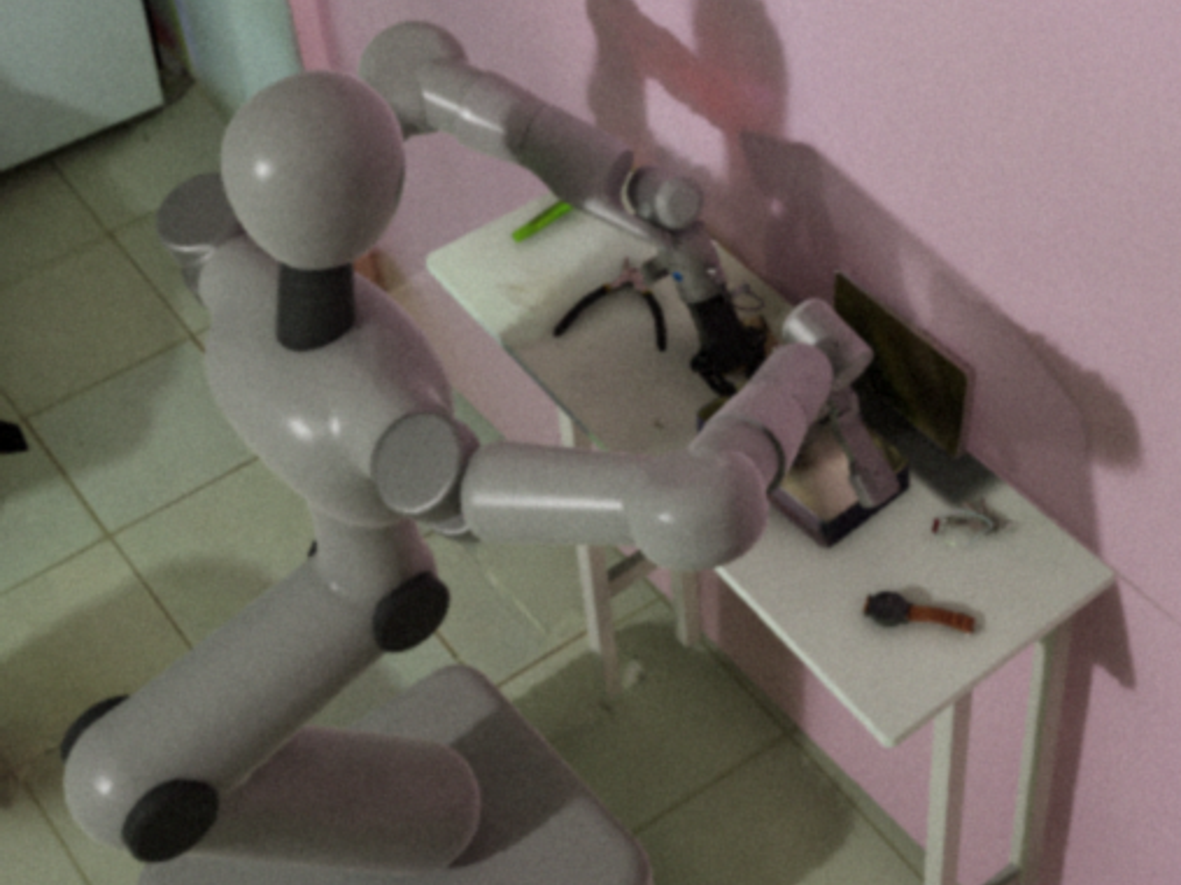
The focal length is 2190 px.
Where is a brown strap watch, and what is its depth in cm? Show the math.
Location: (888, 602)
Edges: (864, 606), (975, 618)
Size in the image = sqrt((975 - 864)^2 + (618 - 606)^2) = 112 px
True size ≈ 12.1 cm
Depth = focal length * true size / size in the image = 2190 * 12.1 / 112 = 236.6 cm
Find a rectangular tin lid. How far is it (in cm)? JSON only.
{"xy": [911, 369], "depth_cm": 252.0}
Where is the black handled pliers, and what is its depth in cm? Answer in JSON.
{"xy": [590, 299], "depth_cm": 271.6}
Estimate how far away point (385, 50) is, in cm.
245.1
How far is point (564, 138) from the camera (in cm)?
239.2
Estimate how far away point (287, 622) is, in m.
2.472
